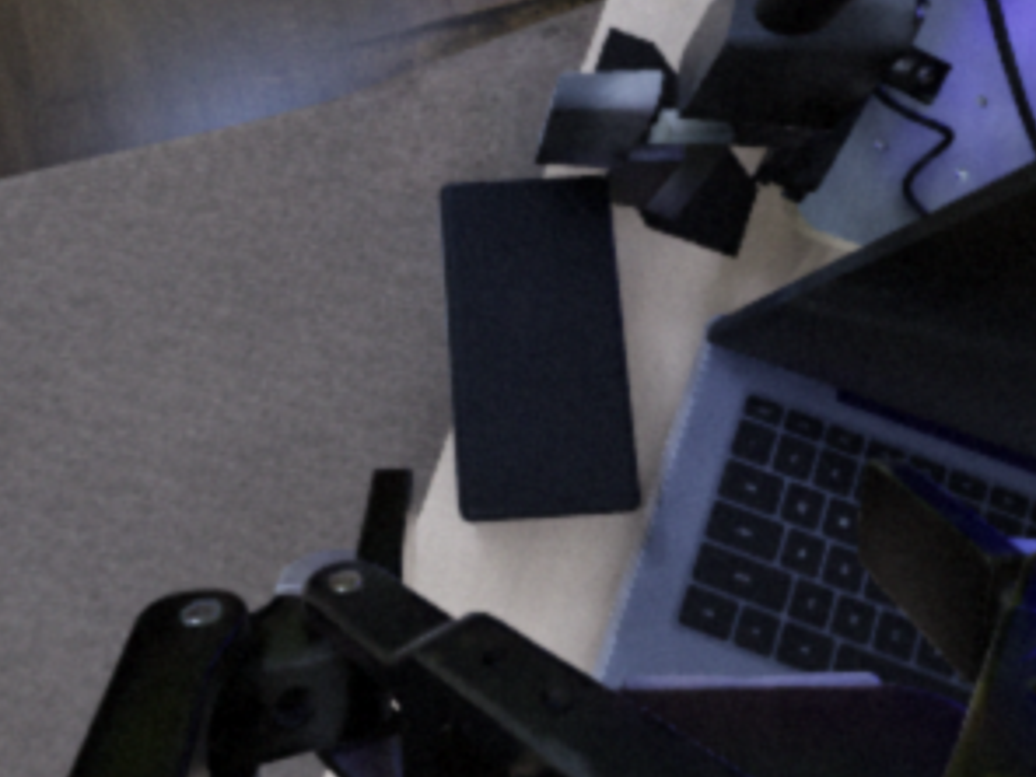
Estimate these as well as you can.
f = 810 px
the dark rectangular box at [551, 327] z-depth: 33.8 cm
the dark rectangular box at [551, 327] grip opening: 7.5 cm
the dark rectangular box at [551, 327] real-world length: 14.2 cm
